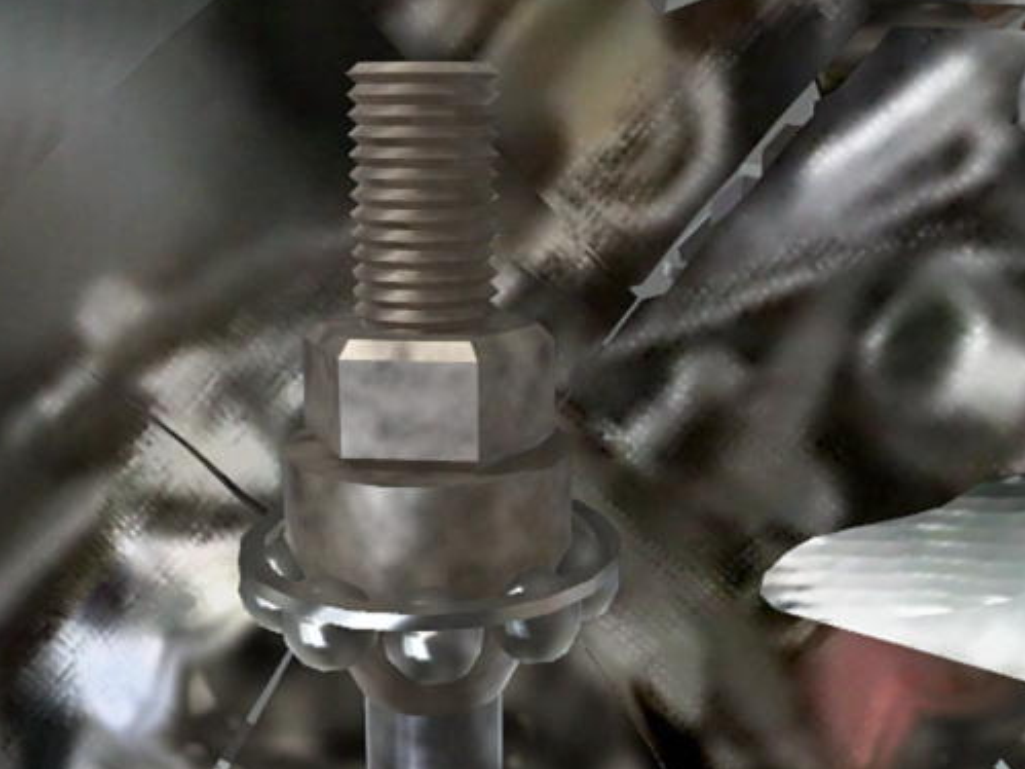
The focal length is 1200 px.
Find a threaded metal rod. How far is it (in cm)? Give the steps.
Pixel: (436, 613)
Edges: (283, 494), (617, 571)
Size in pixels = √((617 − 283)² + (571 − 494)²) = 343 px
Physical size ≈ 2.1 cm
Distance = focal length × physical size / size in pixels = 1200 × 2.1 / 343 = 7.3 cm
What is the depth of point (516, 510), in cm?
7.2
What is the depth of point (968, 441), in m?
0.11
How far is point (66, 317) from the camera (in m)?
0.11
